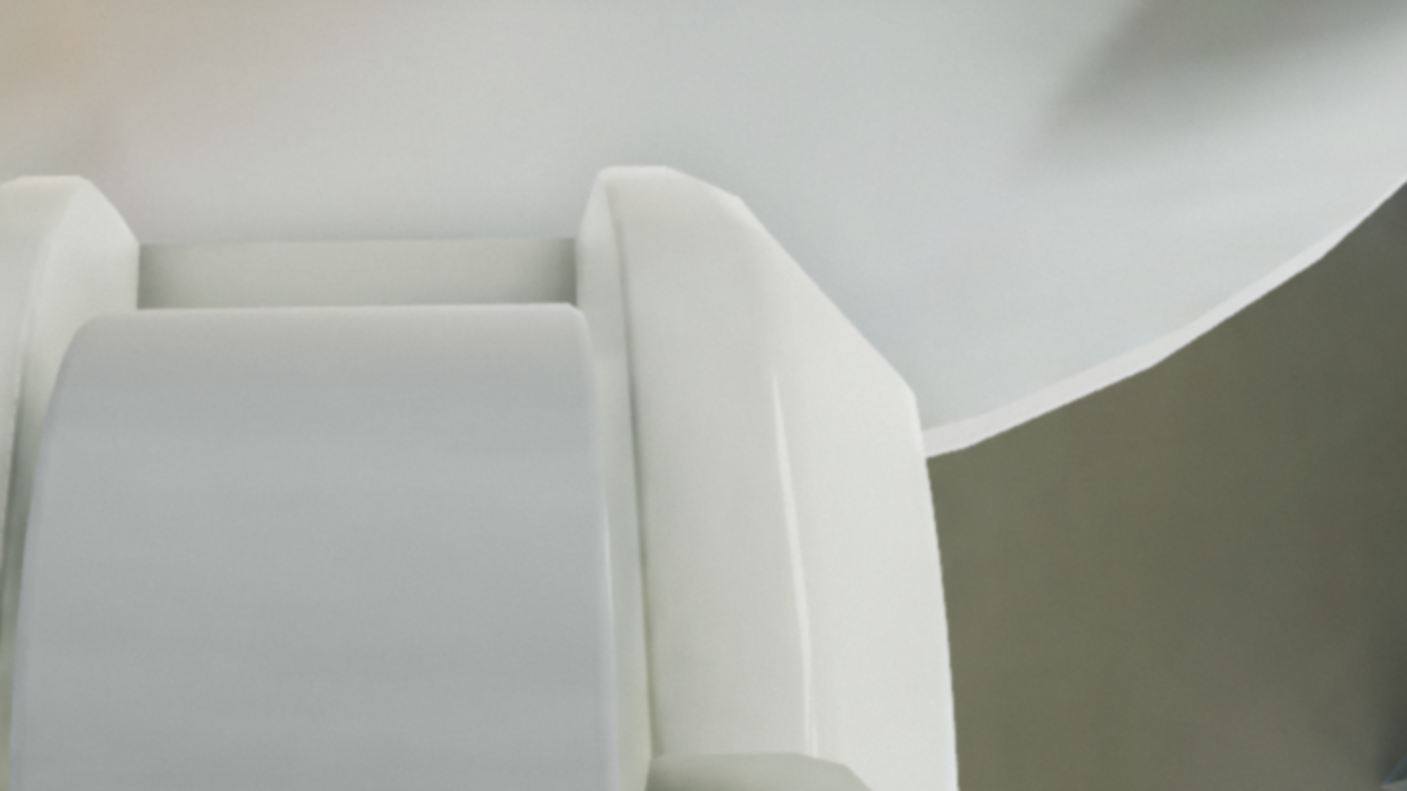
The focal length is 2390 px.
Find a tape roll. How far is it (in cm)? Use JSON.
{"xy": [409, 620], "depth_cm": 7.2}
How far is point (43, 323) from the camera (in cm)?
9.6
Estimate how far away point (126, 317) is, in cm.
8.5
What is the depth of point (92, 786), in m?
0.07
